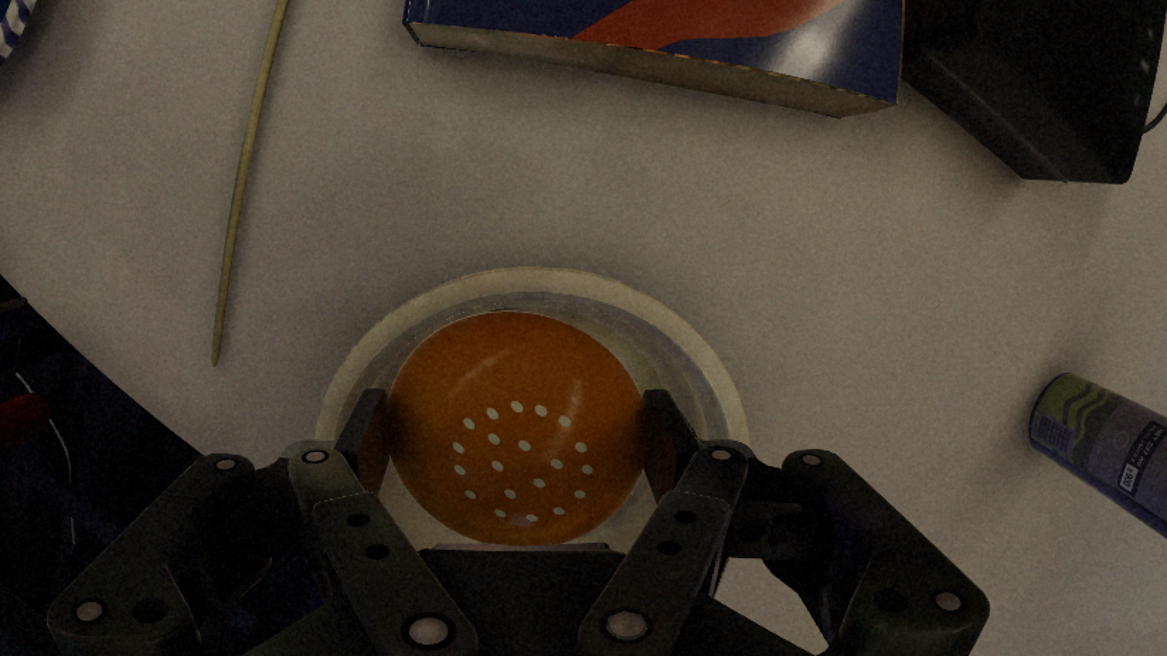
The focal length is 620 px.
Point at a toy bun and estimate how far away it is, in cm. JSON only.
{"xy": [550, 472], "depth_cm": 14.4}
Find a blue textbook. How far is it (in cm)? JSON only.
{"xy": [742, 3], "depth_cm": 19.2}
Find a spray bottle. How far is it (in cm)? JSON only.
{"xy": [1133, 473], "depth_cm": 16.6}
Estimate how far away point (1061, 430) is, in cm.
22.3
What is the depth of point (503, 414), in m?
0.14
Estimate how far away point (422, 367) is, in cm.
15.3
